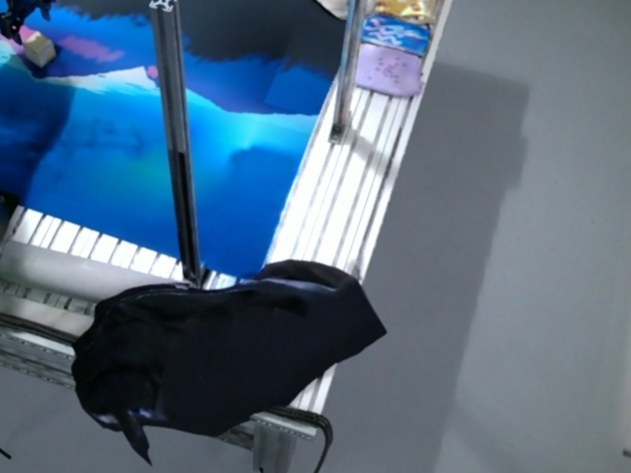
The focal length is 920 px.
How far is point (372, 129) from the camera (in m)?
2.093
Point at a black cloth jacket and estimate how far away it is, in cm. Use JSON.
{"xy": [321, 319], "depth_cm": 181.5}
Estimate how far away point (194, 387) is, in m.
1.750
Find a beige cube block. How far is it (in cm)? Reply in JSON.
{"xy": [37, 45], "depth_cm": 215.4}
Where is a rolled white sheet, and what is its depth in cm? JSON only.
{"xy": [65, 278], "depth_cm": 187.5}
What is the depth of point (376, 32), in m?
2.197
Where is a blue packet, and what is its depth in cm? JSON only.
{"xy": [387, 37], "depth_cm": 218.8}
